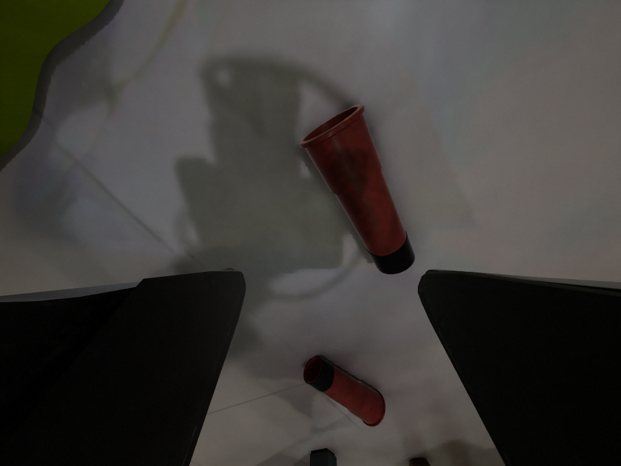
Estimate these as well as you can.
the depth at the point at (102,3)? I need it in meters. 0.125
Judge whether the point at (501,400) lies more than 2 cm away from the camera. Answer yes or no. Yes.
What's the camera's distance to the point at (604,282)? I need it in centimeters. 4.1
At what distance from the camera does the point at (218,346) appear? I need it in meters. 0.068
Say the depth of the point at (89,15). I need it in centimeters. 12.7
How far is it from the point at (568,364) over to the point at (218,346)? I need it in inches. 3.2
